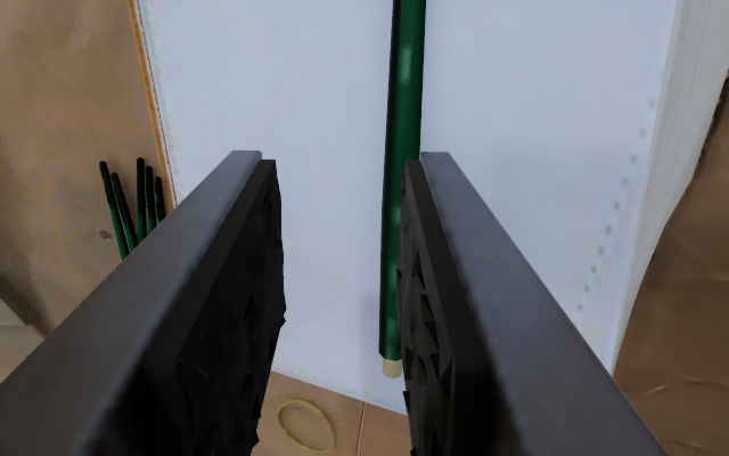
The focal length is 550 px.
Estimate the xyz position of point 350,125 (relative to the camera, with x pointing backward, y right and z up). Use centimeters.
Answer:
(-11.1, -0.3, 2.0)

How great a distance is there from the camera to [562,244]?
10.1 cm

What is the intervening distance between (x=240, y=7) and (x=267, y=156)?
31 millimetres

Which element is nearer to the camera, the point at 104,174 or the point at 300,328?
the point at 300,328

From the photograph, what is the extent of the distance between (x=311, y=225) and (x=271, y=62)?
36 mm

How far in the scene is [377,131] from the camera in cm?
10.9

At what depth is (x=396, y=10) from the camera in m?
0.10

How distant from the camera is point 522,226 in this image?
0.10m

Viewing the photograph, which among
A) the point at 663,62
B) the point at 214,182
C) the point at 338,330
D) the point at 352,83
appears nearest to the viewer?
the point at 214,182

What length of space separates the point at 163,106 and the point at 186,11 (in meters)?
0.02

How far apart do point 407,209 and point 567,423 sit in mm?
38

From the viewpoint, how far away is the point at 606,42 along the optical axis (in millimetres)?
85

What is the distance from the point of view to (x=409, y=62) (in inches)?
3.83

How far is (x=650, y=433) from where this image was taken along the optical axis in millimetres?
28

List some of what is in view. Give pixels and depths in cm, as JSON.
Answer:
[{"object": "stick", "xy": [119, 226], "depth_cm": 28.5}]

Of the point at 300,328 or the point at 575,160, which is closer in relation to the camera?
the point at 575,160

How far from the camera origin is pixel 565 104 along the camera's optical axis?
0.299ft

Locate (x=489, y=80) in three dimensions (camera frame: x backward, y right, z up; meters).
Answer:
(-0.095, 0.021, 0.025)
